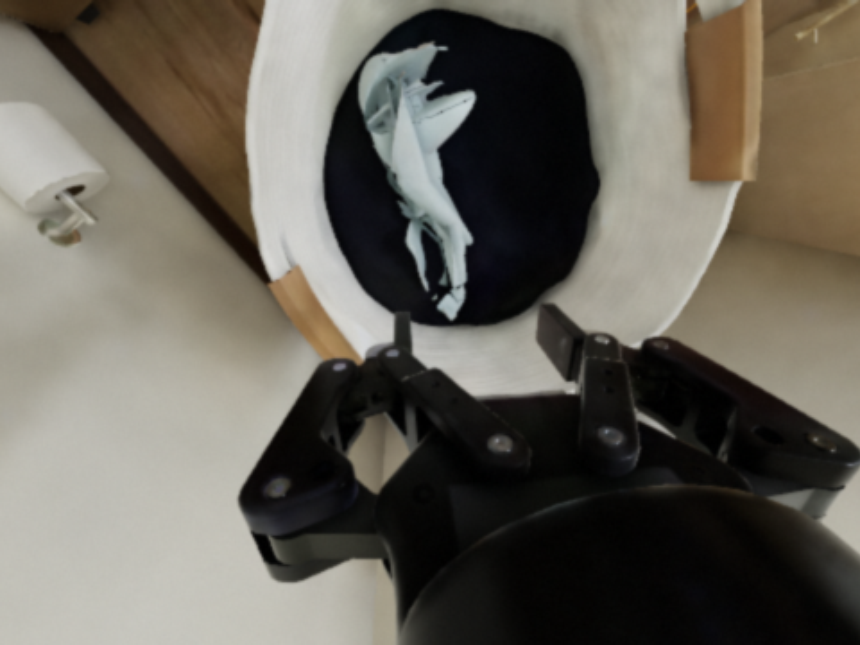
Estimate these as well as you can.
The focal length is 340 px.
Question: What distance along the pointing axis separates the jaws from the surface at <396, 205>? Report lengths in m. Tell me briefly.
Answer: 0.291 m from the fingertips.

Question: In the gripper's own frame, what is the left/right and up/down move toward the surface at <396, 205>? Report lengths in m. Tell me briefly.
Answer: Go 0.043 m left and 0.023 m up.

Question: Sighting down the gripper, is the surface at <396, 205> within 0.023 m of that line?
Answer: No

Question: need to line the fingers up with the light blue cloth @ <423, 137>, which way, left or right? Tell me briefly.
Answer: The answer is left.

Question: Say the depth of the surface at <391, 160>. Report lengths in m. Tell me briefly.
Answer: 0.367 m.

